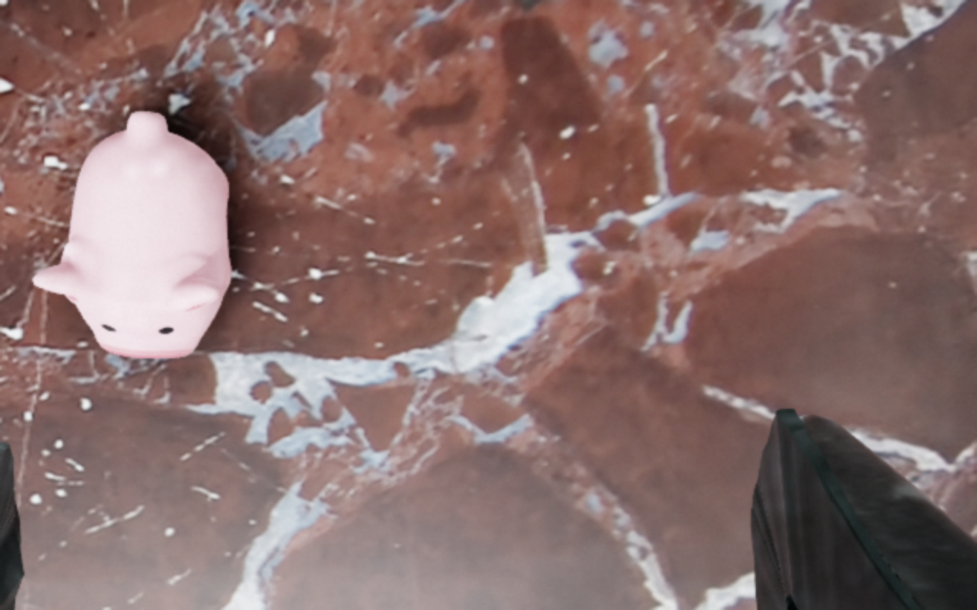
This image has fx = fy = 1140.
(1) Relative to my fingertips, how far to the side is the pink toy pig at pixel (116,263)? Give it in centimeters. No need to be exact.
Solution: 6 to the left
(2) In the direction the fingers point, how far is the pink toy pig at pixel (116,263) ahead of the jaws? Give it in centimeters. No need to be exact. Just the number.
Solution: 12
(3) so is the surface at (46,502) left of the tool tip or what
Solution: Yes
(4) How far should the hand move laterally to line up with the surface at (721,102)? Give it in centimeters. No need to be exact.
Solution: 6 to the right
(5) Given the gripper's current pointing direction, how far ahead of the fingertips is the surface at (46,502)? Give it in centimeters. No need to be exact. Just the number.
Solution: 11
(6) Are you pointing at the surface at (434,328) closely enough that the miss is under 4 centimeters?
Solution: No
